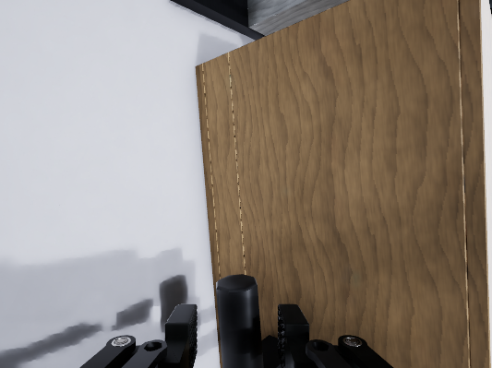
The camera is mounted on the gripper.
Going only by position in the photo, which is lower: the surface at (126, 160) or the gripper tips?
the gripper tips

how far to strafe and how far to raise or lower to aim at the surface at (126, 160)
left by 4.7 cm, up by 6.4 cm

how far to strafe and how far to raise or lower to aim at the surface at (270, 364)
right by 1.3 cm, down by 1.7 cm

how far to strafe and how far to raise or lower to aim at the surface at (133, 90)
left by 4.5 cm, up by 9.4 cm

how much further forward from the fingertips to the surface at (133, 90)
2.0 cm

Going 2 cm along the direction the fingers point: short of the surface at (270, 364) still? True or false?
false

